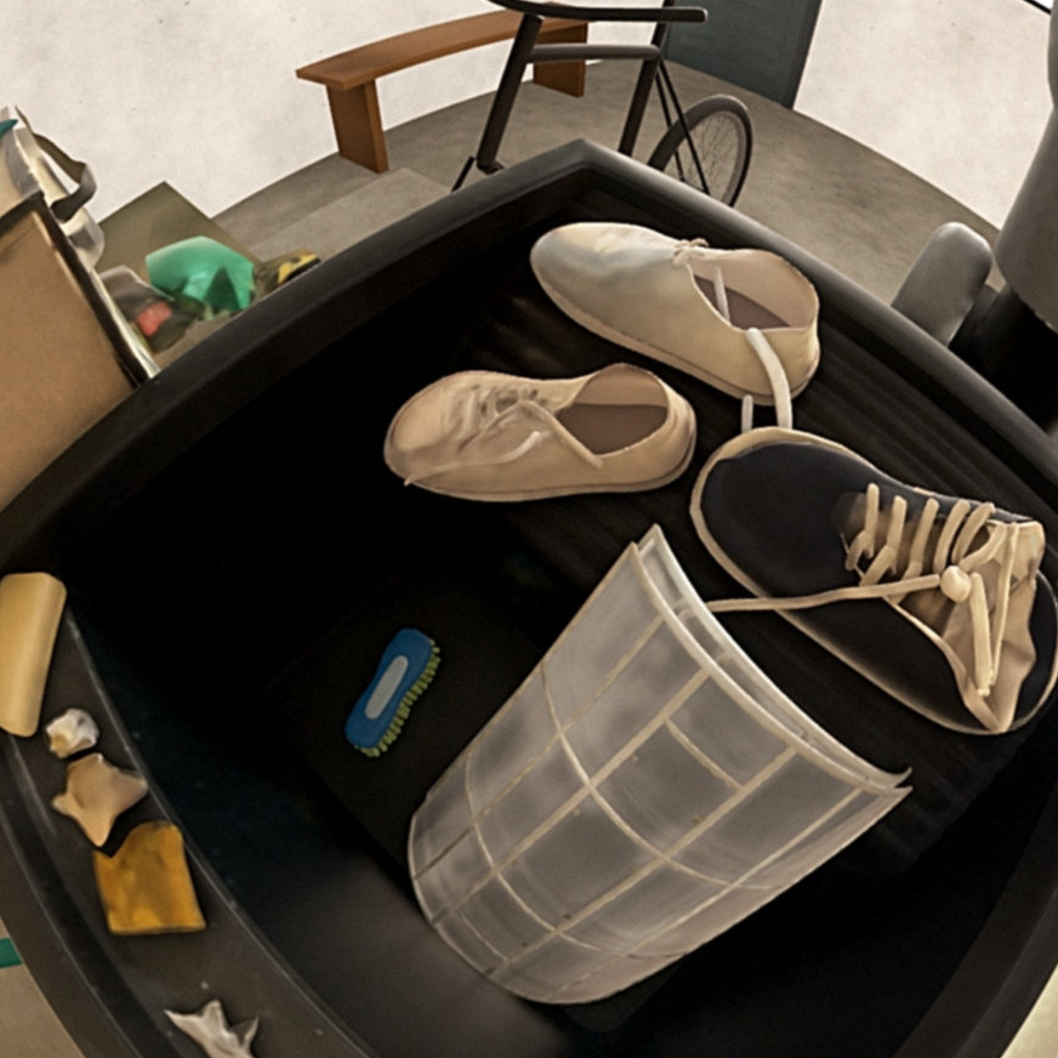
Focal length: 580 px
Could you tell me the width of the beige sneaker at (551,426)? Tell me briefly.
About 0.073 metres, judging by the image.
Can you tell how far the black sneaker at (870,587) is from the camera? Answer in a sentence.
It's roughly 0.248 metres from the lens.
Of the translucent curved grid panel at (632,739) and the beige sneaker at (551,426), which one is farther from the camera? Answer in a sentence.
The beige sneaker is deeper.
